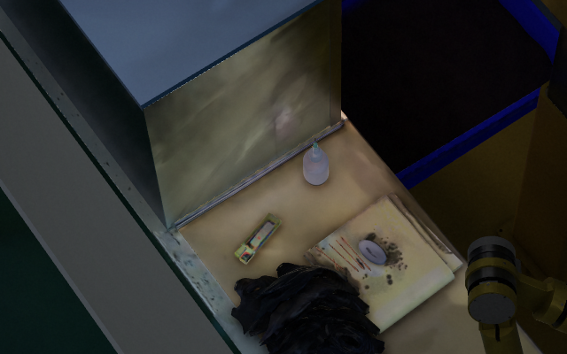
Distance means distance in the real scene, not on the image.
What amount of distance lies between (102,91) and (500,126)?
1.298 m

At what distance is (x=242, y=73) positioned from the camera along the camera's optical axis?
2.541m

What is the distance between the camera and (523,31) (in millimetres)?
3679

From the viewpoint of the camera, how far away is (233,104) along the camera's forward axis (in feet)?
8.536

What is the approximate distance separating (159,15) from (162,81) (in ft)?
0.355

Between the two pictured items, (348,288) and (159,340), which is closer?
(159,340)

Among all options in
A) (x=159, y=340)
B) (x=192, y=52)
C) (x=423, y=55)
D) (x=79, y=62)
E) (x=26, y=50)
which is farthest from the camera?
(x=423, y=55)

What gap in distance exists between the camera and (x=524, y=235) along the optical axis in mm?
3219

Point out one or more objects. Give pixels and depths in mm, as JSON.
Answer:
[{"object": "small flat rectangular block", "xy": [268, 220], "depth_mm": 2800}, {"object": "board", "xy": [404, 246], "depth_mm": 2765}, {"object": "dark jagged sheets", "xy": [275, 293], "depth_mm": 2700}, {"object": "blue tray", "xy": [434, 155], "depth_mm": 3482}]

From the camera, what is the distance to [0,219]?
2.830m

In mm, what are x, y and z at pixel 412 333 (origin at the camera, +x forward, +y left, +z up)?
(2718, -194, -236)

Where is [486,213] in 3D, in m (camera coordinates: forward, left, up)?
(3.314, -0.374, -0.068)

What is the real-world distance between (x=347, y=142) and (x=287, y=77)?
270 millimetres

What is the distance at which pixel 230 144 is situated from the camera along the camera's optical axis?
2699 mm

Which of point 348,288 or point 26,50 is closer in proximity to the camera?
point 348,288

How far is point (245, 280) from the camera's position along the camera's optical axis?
2.761 metres

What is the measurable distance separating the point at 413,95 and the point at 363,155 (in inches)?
30.49

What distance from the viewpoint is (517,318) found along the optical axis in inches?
126.60
